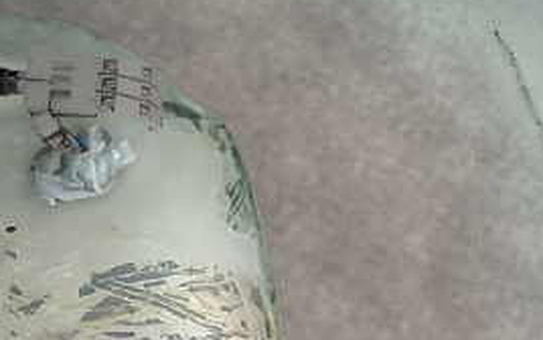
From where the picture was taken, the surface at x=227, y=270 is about 1.82 meters away.
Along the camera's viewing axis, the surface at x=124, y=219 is 1.80 meters out.
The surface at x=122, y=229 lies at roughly 1.79 meters from the camera.
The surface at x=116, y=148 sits 1.82 meters from the camera.
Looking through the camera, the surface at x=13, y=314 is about 1.72 meters away.
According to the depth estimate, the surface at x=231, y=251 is 1.84 meters from the camera.
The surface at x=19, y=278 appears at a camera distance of 1.74 meters.
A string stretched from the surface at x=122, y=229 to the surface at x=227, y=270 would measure 0.22 meters.
